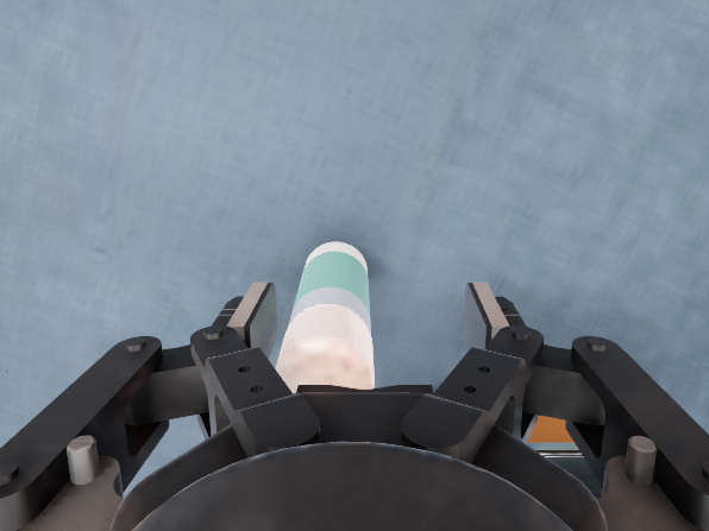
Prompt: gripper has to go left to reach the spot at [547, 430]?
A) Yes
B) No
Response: B

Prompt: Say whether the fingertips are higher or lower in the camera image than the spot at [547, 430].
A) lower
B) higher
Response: B

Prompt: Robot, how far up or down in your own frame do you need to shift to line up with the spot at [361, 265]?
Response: Up by 0.4 inches

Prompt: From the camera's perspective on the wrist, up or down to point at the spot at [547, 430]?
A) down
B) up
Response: A

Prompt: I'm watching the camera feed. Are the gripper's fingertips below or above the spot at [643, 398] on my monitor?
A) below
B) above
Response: B

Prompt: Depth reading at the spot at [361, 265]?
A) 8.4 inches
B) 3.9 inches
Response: A

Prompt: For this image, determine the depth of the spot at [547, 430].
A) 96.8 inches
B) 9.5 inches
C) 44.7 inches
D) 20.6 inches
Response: B

